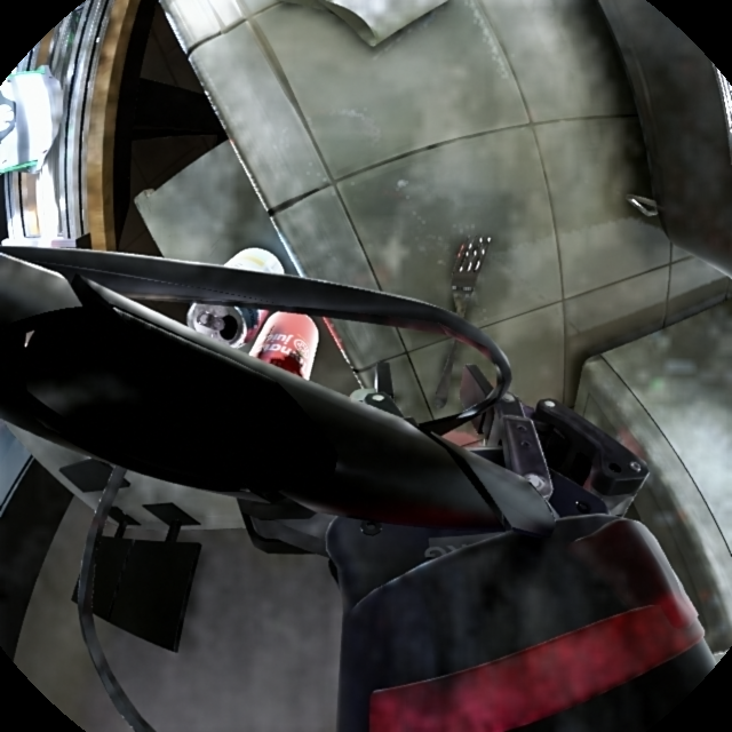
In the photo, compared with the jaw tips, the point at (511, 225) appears higher.
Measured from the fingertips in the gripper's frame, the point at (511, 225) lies 7.8 cm right, 9.0 cm up and 8.1 cm forward.
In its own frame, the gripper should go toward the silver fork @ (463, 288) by 4.4 cm right and 3.6 cm up.
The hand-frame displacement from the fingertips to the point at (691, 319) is 33.3 cm right, 3.5 cm up and 7.2 cm forward.
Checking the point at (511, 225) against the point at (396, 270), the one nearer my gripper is the point at (396, 270).
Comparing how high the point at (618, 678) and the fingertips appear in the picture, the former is lower.
